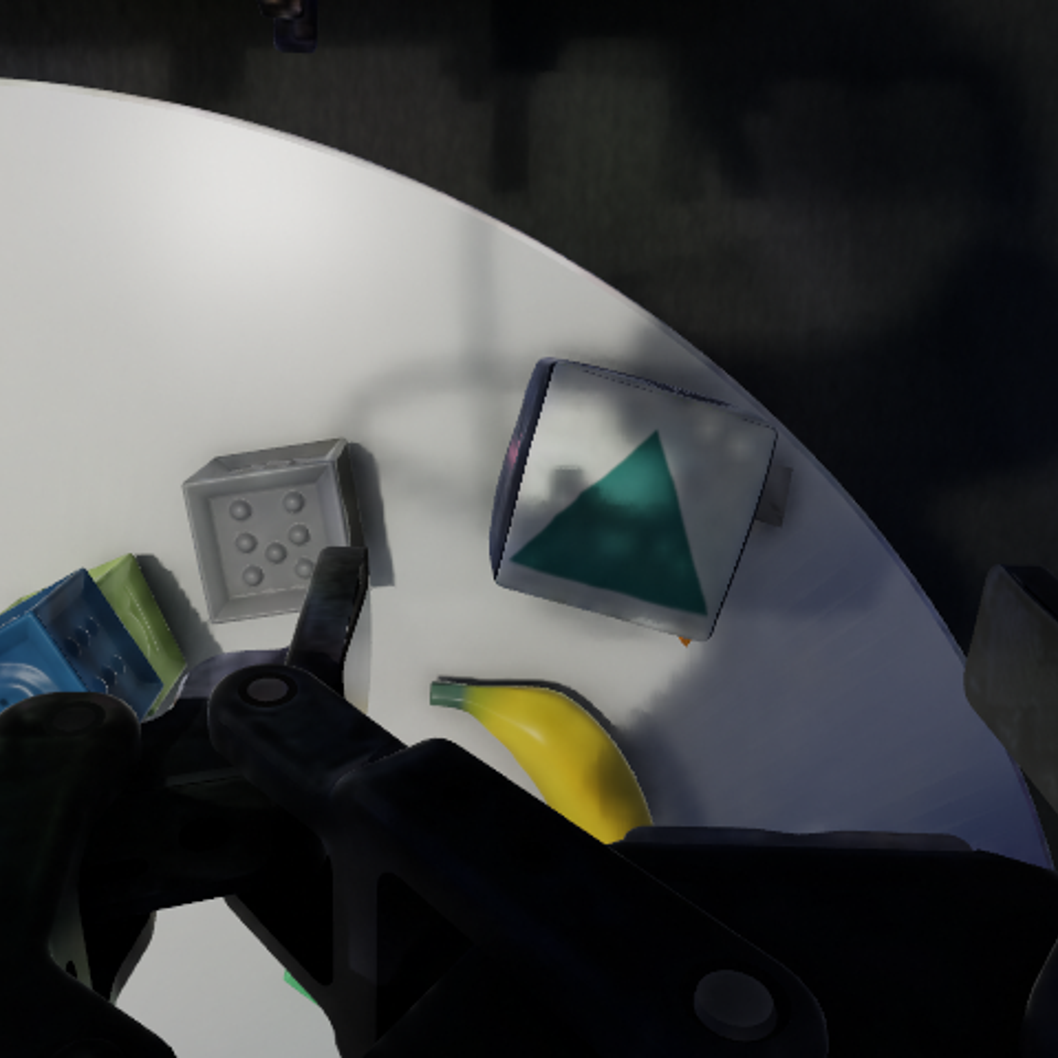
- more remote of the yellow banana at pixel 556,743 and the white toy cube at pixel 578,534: The yellow banana.
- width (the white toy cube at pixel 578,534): 9cm.
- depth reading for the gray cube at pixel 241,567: 41cm.
